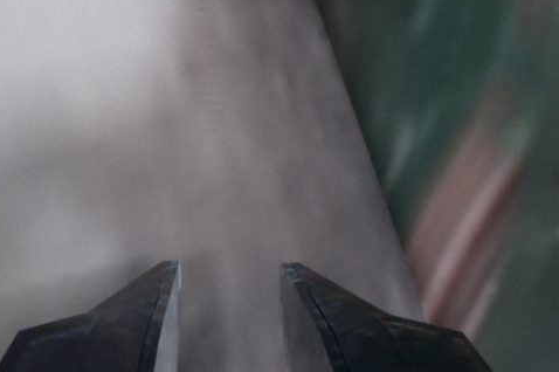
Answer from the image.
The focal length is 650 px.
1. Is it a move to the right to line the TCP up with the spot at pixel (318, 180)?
yep
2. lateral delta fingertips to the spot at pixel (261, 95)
8 mm to the right
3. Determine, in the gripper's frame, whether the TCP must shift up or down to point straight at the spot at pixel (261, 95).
up
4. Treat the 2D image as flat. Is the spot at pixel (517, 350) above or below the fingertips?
below
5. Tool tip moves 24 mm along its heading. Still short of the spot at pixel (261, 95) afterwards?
yep
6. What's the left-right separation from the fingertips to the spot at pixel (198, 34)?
5 mm to the left
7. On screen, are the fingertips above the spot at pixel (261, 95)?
nope
